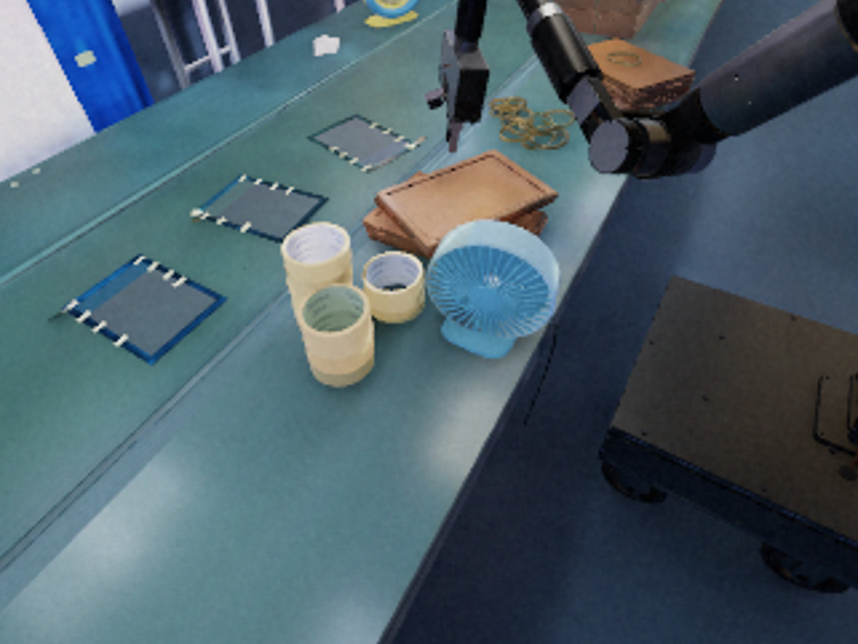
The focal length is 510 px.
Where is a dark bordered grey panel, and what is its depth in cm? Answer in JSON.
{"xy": [239, 196], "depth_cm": 98.7}
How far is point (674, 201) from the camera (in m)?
2.122
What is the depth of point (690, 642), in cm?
105.7
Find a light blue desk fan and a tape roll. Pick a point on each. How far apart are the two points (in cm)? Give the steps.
Light blue desk fan: at (471, 289), depth ≈ 63.5 cm
Tape roll: at (354, 300), depth ≈ 64.0 cm
Difference across the image ≈ 14.7 cm
Depth difference = 64.0 − 63.5 = 0.5 cm
Distance = √(difference across the image² + depth difference²) = √(14.7² + 0.5²) = 14.7 cm
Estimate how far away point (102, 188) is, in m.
1.028
